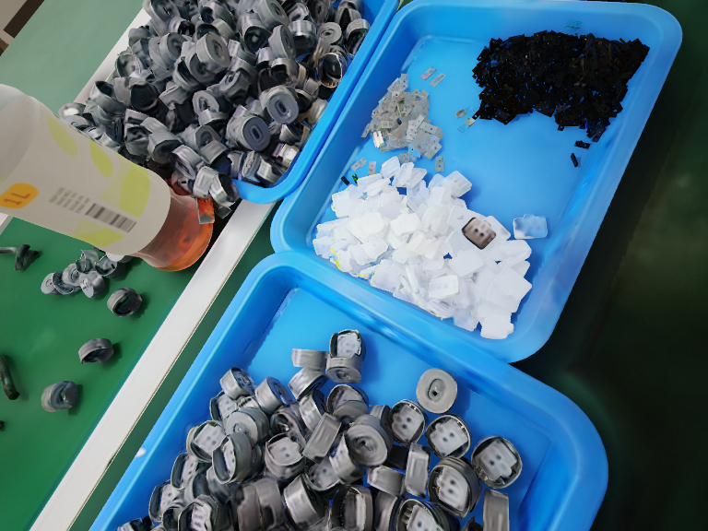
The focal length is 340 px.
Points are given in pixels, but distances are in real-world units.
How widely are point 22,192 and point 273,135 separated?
18.0 cm

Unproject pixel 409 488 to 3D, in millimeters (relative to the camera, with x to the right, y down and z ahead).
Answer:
(33, 132, 202)

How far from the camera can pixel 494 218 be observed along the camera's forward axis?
0.248 metres

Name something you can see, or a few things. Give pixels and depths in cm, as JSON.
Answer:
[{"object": "empty housing", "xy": [127, 303], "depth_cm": 36.1}, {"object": "blue tray", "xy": [432, 31], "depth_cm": 33.1}]

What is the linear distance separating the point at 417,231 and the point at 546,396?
0.422ft

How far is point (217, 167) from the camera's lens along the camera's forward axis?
0.310 metres

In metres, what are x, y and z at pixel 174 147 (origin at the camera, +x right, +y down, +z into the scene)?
(-0.159, -0.105, 0.302)

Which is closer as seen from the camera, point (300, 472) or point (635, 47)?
point (300, 472)

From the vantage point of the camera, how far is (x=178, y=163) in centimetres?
30.2

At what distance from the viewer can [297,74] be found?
1.041 ft

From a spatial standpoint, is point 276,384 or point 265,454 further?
point 276,384

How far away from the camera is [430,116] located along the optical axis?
0.308 m

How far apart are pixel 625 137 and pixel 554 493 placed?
0.218 metres

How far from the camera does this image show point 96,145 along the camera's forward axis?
10.16 inches

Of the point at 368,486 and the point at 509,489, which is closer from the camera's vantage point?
the point at 509,489

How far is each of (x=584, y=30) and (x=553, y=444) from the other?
30.3 cm

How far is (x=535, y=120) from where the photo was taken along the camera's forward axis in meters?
0.273

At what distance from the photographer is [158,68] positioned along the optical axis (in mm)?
348
